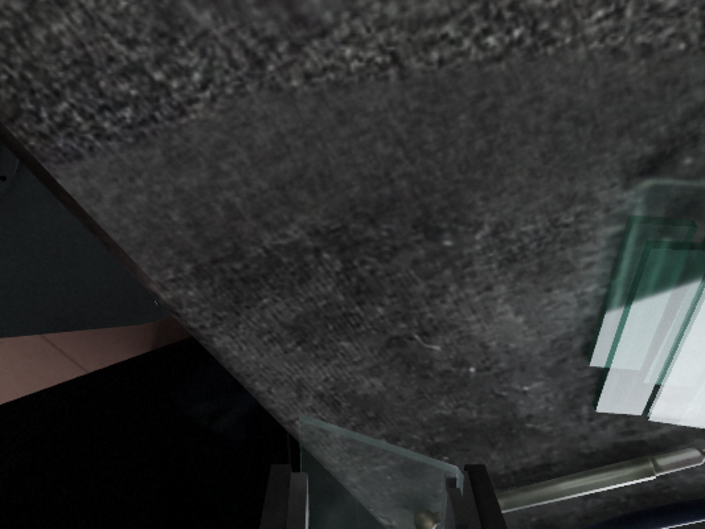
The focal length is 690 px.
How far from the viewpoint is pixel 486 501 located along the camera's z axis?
116mm

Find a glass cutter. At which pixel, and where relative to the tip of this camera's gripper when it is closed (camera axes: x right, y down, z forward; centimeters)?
(627, 470), offset (13.6, 6.4, 23.2)

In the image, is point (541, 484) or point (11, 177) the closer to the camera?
point (541, 484)

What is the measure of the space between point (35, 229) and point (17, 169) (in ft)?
0.24

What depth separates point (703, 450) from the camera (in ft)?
1.16

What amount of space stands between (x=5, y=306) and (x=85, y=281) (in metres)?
0.10

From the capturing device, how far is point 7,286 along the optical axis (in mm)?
724

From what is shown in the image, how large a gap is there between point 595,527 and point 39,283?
0.59 metres

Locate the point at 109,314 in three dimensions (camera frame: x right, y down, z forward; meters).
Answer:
(-0.272, 0.055, 0.762)

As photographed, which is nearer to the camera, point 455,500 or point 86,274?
point 455,500

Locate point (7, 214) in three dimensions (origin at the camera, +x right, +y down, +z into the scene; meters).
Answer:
(-0.335, -0.048, 0.659)

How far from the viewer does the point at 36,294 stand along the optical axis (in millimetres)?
735

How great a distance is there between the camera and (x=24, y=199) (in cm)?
64.7

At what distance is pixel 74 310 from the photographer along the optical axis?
755 millimetres

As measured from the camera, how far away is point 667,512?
0.39 metres

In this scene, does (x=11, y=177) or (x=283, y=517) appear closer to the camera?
(x=283, y=517)

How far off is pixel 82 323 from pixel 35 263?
0.10 m

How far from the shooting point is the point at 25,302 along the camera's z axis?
0.74m
